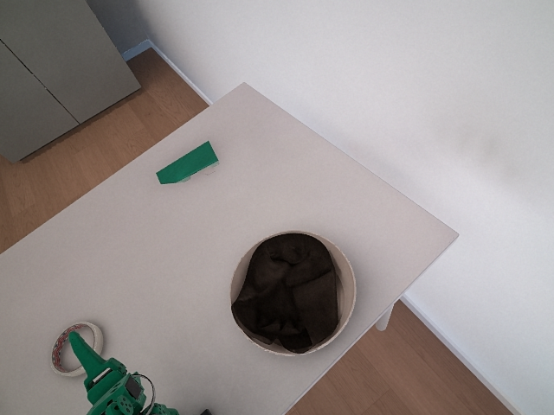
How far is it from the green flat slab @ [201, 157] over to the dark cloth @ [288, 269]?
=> Approx. 36.8 centimetres
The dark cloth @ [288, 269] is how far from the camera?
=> Approx. 61.9 centimetres
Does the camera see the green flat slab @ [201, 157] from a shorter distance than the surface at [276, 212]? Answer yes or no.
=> No
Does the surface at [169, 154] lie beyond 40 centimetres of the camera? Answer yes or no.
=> Yes
